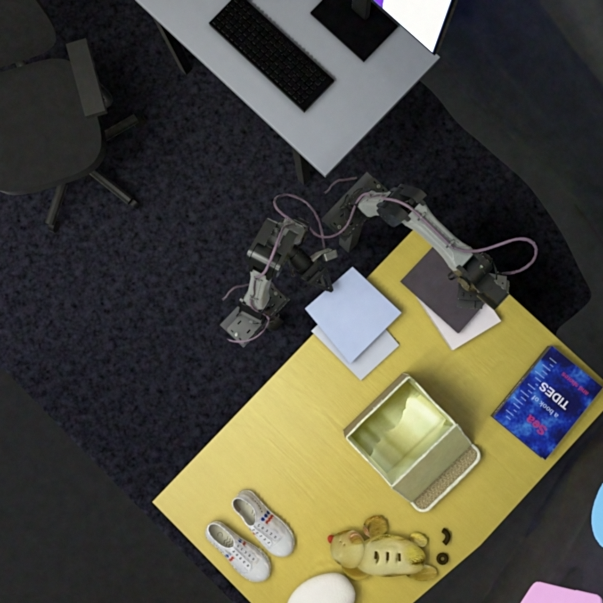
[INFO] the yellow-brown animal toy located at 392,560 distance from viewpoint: 1.83 meters
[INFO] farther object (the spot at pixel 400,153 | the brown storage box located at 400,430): The spot at pixel 400,153
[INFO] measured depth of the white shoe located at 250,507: 1.92 meters
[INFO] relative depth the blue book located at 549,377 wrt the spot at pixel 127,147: -0.91 meters
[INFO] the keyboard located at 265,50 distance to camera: 2.01 meters
